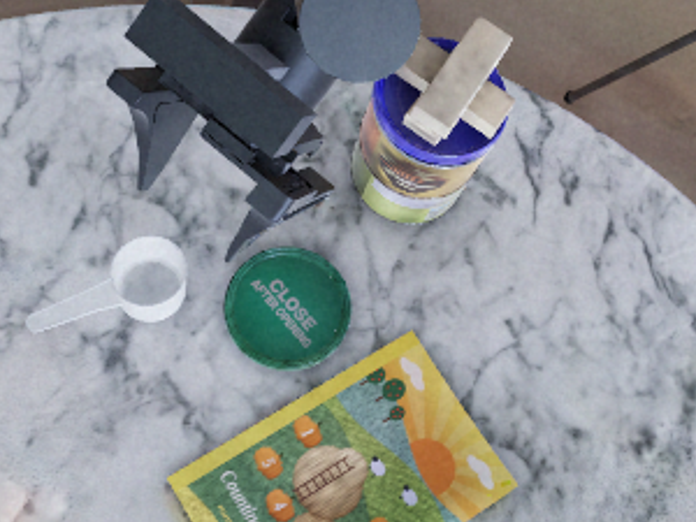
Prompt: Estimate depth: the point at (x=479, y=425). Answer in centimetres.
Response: 76.7cm

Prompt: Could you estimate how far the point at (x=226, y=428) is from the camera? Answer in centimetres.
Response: 74.3cm

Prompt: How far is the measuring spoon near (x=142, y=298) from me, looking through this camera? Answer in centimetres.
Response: 75.9cm

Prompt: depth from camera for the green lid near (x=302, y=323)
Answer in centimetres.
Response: 76.5cm

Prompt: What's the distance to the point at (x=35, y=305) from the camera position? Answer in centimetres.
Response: 74.9cm

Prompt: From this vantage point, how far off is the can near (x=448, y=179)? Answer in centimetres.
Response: 70.7cm

